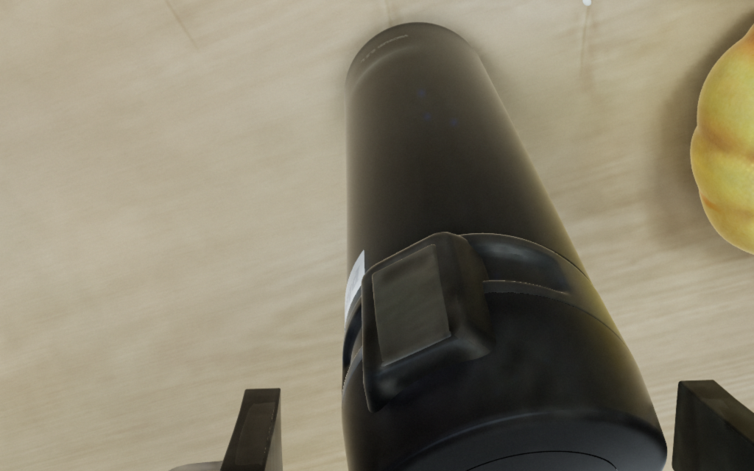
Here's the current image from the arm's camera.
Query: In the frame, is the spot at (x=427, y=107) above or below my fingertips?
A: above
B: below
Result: A: above
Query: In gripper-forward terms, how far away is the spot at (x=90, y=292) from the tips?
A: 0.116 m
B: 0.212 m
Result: B: 0.212 m
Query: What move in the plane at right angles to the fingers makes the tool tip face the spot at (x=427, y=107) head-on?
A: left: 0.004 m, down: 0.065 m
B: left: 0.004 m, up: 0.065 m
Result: B: left: 0.004 m, up: 0.065 m
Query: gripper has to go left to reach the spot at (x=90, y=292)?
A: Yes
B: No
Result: A: Yes
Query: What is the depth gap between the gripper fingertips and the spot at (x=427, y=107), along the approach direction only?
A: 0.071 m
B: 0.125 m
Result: A: 0.071 m
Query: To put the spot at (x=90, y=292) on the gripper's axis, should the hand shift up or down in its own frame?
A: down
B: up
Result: A: down
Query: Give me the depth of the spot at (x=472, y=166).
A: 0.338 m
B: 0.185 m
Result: B: 0.185 m
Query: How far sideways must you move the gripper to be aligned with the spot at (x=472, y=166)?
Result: right: 0.004 m
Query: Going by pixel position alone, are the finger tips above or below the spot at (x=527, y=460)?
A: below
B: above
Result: B: above
